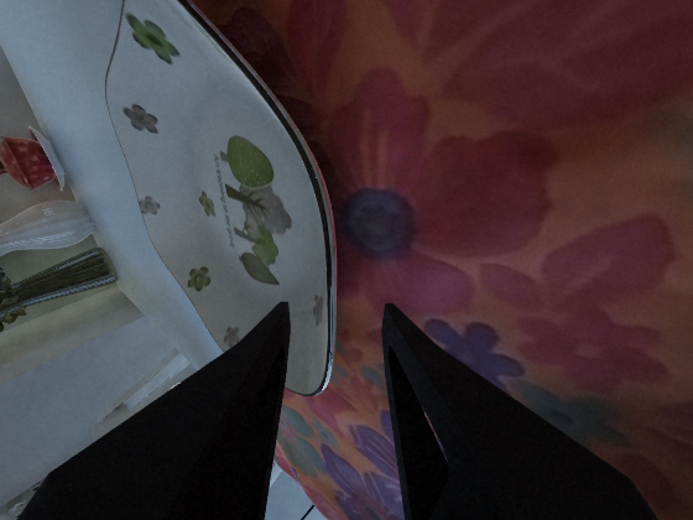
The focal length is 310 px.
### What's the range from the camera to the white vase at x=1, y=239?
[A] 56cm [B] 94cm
A

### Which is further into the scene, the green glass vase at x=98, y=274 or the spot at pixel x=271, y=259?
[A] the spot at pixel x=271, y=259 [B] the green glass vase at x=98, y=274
B

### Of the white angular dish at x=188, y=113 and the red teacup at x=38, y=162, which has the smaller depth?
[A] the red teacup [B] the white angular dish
B

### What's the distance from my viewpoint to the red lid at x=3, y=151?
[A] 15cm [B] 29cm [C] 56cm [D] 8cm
C

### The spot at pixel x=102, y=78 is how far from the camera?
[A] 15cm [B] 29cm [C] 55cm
B

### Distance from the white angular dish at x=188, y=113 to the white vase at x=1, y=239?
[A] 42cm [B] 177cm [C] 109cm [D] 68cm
D

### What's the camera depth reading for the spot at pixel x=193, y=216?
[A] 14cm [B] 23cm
B

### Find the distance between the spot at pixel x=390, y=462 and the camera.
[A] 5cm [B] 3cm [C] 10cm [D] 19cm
D

